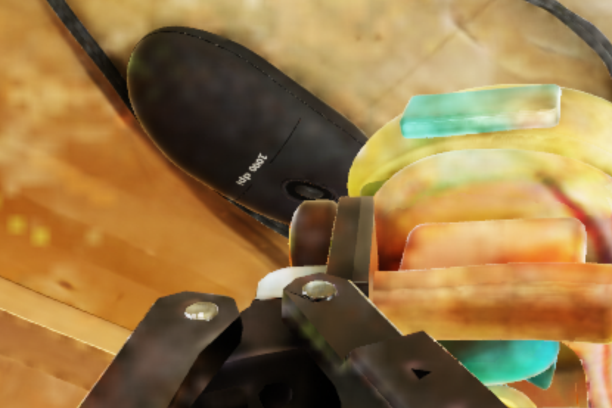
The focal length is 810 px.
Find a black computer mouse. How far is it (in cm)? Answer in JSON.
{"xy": [180, 77], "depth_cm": 30.4}
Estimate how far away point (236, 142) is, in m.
0.312
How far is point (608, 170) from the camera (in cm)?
15.8
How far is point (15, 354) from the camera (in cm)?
44.5
